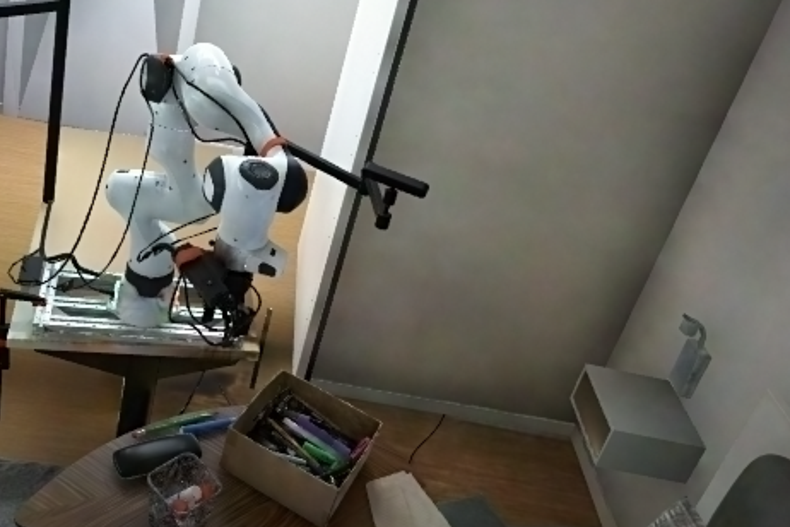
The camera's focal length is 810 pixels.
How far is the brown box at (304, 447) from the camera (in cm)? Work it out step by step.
Actual span ≈ 24.2 cm
Edge pixels: (243, 410), (355, 478)
Span in the image = √((355 - 243)² + (478 - 410)²) = 131 px
Distance from the camera = focal length · actual span / span in the image = 810 · 24.2 / 131 = 149.6 cm
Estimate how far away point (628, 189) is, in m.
2.81
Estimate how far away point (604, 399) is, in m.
2.51
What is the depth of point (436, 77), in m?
2.61
